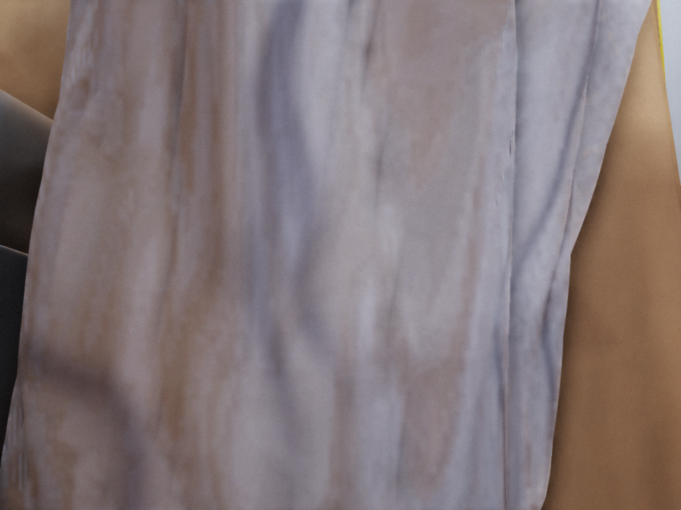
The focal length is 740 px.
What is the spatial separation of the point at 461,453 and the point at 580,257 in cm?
5.7

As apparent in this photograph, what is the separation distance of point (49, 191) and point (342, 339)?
0.125ft

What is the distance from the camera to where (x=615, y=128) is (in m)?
0.114

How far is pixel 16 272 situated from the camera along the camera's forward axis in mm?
108

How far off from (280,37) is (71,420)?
0.127 ft

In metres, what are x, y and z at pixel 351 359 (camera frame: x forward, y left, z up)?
(0.062, -0.001, -0.009)

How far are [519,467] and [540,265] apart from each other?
22 mm

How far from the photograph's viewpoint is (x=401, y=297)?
0.212 feet

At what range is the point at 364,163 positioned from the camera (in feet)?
0.218

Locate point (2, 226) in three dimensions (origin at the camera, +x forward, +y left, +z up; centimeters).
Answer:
(13.6, 6.2, 0.5)

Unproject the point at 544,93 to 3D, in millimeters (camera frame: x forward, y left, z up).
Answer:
(81, -22, 18)

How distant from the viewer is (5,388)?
0.345 ft

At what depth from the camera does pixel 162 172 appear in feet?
0.236

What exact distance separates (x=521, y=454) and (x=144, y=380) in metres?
0.039

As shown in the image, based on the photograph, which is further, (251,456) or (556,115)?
(556,115)

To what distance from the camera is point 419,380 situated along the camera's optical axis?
6.4 centimetres

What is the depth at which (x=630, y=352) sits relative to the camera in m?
0.104

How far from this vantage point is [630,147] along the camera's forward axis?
0.368 feet

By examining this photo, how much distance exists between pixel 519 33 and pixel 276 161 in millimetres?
35
